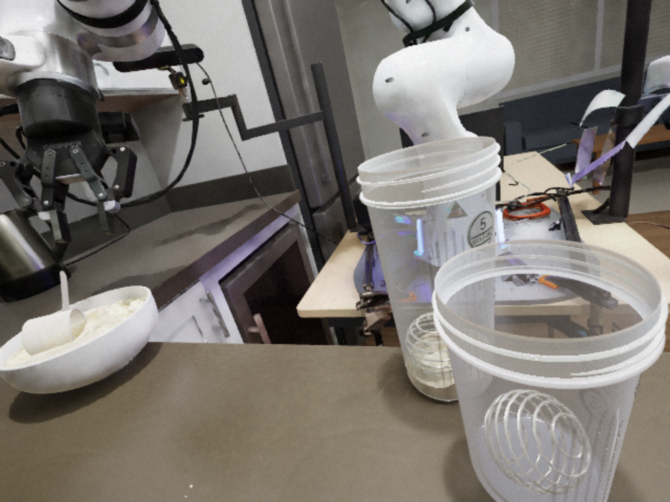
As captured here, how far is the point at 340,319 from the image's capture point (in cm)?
69.4

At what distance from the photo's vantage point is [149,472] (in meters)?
0.262

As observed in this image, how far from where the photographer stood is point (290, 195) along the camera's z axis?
119.7 centimetres

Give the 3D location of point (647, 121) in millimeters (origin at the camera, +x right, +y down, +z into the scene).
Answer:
(568, -235, 595)

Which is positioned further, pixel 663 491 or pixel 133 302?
pixel 133 302

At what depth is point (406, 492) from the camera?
0.205 m

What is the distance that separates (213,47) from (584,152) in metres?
1.164

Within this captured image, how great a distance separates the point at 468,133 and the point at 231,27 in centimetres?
94.3

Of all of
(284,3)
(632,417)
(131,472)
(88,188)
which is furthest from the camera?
(88,188)

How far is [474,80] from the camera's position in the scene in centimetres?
52.1

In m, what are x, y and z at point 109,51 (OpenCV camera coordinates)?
(-0.293, -0.259, 0.425)

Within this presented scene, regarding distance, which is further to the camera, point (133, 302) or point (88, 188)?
point (88, 188)

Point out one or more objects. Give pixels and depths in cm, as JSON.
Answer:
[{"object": "cup", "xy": [530, 351], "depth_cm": 12.2}, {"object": "scoop", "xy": [44, 331], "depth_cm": 37.3}, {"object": "white bowl", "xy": [116, 355], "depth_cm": 36.2}, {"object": "orange cord", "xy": [534, 217], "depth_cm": 80.4}, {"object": "electric kettle", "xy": [50, 279], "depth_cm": 80.3}]

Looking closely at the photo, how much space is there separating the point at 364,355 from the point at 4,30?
20.65 inches

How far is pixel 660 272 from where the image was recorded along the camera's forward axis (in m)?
0.546

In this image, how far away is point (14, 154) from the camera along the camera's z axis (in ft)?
1.379

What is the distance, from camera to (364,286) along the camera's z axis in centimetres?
66.7

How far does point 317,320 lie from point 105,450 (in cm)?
106.6
